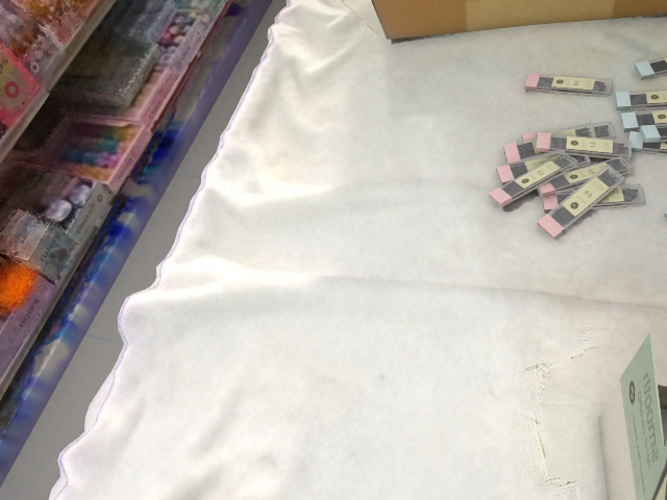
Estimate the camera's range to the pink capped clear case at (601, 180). That's 43.0 centimetres.
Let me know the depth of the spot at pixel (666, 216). Maybe 41.3 centimetres.
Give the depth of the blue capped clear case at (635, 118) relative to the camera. 46.4 centimetres, roughly.
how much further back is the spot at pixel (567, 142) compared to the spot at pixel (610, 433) The spot at pixel (567, 142) is 14.0 centimetres farther back.
